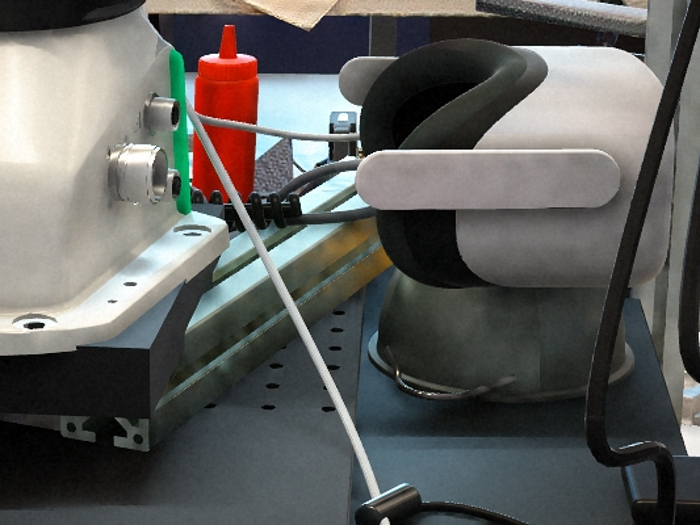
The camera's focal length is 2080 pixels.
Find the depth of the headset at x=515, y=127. 85.5 centimetres
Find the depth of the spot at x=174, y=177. 86.6 centimetres
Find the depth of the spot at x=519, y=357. 92.5 centimetres
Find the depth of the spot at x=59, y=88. 80.2 centimetres
